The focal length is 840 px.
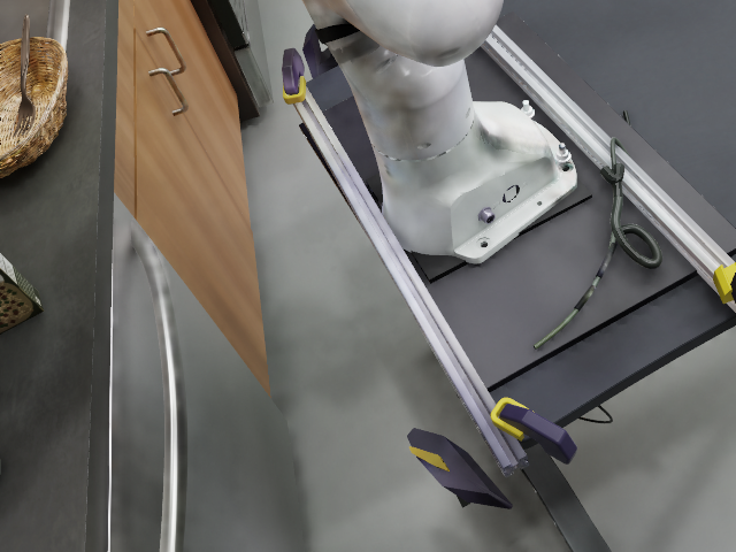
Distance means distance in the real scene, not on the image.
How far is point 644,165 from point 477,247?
211mm

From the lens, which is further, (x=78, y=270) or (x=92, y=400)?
(x=78, y=270)

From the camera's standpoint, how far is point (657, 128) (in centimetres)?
97.7

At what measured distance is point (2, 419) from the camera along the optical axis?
33.70 inches

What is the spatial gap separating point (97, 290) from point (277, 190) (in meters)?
1.219

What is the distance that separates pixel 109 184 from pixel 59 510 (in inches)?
16.78

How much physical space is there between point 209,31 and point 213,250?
72.0 cm

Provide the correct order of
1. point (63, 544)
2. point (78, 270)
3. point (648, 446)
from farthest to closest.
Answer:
point (648, 446) > point (78, 270) > point (63, 544)

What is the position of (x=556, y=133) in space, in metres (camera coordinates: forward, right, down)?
(0.993, 0.221, -0.167)

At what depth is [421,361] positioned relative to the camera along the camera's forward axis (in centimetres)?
176.6

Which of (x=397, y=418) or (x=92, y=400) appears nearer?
(x=92, y=400)

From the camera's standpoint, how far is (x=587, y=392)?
32.34 inches

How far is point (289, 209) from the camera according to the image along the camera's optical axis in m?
2.081

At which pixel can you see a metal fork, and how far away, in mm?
(28, 106), 1103 mm

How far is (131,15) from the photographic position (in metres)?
1.427

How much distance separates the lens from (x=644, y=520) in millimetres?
1492

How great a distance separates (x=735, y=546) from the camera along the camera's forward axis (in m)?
1.435

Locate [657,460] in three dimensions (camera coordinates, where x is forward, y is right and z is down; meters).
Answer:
(1.544, 0.529, 0.338)

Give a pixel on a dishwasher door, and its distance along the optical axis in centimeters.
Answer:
(174, 454), 88.0 centimeters
